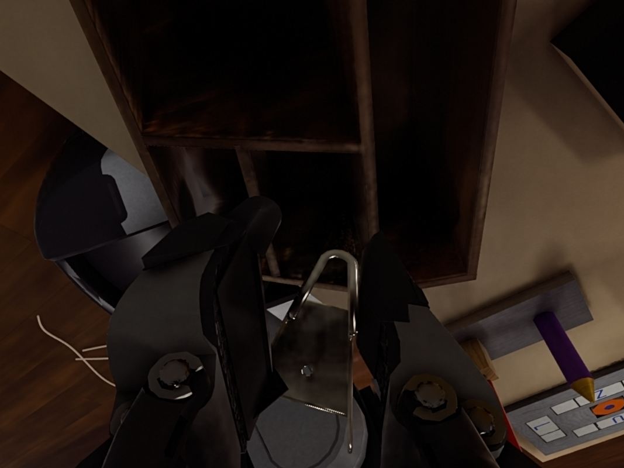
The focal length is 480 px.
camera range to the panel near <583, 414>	655 mm
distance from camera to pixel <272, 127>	221 mm
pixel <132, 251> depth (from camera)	1073 mm
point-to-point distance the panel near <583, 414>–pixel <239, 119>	650 mm
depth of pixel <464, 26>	206 mm
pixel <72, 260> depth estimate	1015 mm
